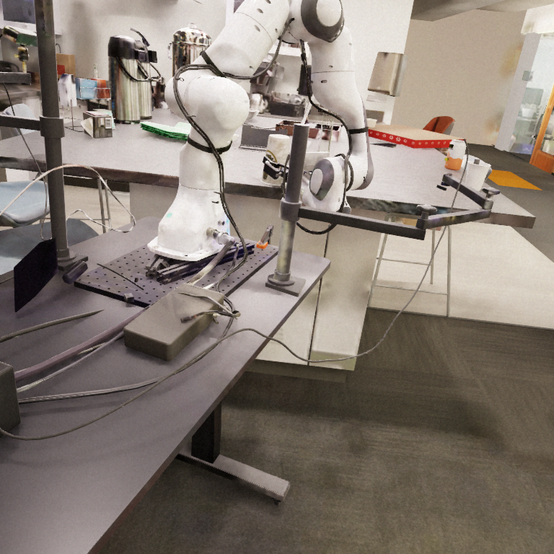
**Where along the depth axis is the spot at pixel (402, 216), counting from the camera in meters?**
2.77

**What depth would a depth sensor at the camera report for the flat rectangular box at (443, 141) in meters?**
2.68

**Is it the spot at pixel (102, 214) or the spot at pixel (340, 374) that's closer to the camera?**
spot at pixel (340, 374)

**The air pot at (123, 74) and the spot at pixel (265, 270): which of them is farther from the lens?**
air pot at (123, 74)

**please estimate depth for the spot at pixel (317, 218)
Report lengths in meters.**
1.07

